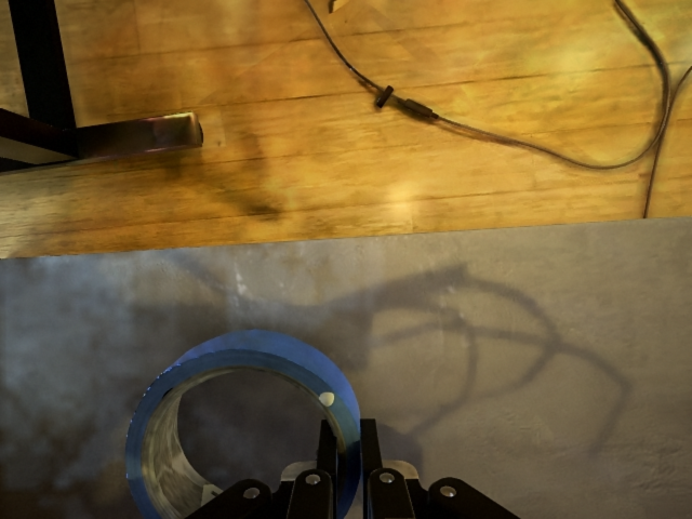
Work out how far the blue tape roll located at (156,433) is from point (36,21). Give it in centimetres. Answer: 105.0
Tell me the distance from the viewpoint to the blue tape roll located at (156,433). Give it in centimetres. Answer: 14.9
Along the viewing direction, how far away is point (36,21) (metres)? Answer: 0.804
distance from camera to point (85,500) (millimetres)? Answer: 197
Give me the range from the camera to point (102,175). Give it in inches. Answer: 37.0
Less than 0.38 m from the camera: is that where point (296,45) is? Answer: No.
